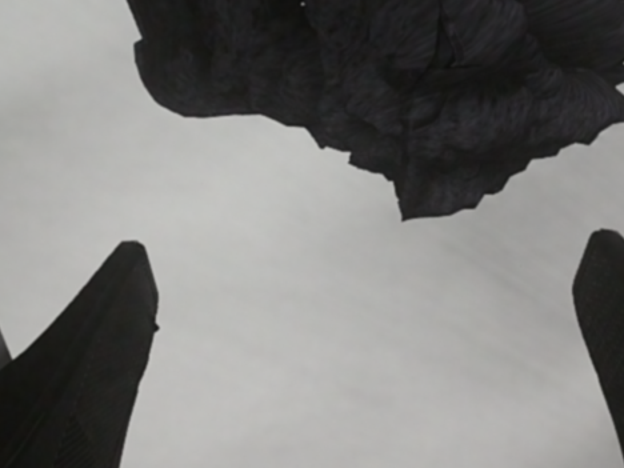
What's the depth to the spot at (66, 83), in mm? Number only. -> 533
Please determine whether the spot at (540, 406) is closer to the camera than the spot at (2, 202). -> yes
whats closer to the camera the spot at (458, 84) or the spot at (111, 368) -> spot at (111, 368)
